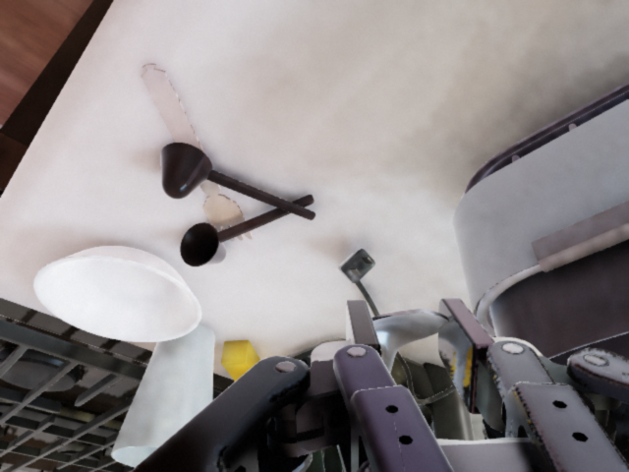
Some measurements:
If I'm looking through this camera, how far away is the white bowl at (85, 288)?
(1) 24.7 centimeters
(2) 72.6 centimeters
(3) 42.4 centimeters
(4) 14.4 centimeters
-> 3
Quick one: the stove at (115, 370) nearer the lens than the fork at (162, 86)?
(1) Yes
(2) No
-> 2
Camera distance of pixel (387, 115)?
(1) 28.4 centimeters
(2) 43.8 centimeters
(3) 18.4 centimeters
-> 1
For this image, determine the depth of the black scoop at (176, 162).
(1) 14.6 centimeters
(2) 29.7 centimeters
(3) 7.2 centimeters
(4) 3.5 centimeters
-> 2
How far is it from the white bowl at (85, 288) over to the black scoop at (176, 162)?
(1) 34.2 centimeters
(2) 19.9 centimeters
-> 2
